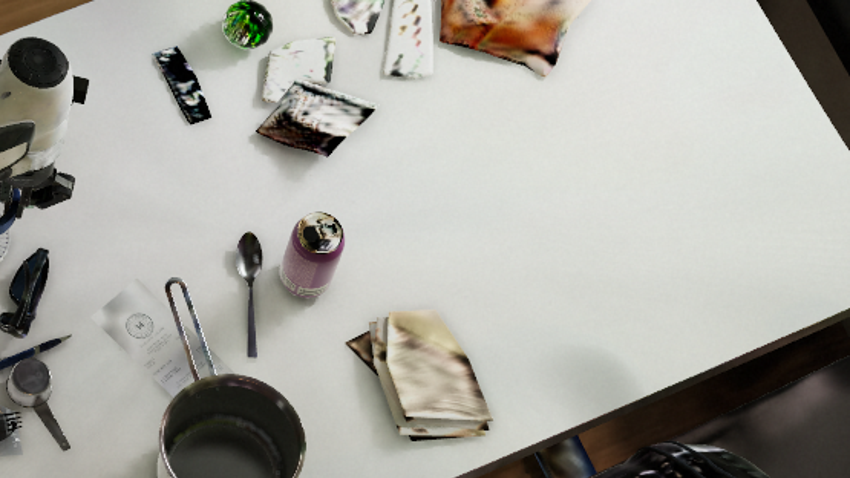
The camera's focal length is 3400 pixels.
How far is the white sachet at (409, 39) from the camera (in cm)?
440.5
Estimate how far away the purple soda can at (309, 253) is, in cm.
401.8
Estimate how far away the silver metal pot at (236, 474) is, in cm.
398.9
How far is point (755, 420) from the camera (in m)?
4.44
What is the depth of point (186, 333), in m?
4.12
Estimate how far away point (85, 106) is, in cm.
422.4
